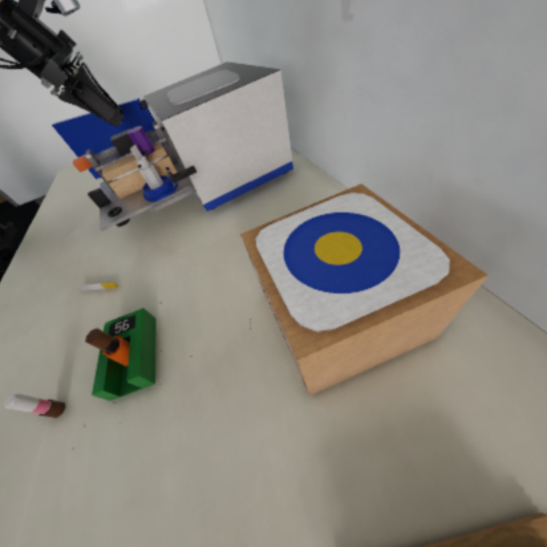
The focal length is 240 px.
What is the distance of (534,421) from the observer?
7.97 inches

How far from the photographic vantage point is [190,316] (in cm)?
31.7

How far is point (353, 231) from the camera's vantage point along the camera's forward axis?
21.1 centimetres

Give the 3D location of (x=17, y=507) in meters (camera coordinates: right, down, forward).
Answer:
(-0.249, 0.226, 0.217)

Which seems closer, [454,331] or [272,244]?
[272,244]

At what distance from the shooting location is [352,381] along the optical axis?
0.783ft

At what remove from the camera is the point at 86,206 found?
0.587 m

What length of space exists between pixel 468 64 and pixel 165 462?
1.413 ft

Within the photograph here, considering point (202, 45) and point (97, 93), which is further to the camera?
point (202, 45)

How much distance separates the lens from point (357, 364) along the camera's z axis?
0.708 ft

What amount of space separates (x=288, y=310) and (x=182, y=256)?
283mm

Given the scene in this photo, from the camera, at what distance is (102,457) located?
0.760ft

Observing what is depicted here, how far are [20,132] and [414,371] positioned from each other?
1218 mm

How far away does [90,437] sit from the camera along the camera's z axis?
0.245m

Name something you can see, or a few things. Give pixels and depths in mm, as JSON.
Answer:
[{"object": "vial", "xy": [53, 406], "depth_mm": 255}, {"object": "green block", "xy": [118, 369], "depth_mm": 273}]

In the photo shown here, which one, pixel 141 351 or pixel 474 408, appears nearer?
pixel 474 408

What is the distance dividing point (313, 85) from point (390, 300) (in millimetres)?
387

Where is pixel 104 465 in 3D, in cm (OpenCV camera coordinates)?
(-16.9, 18.9, 22.7)
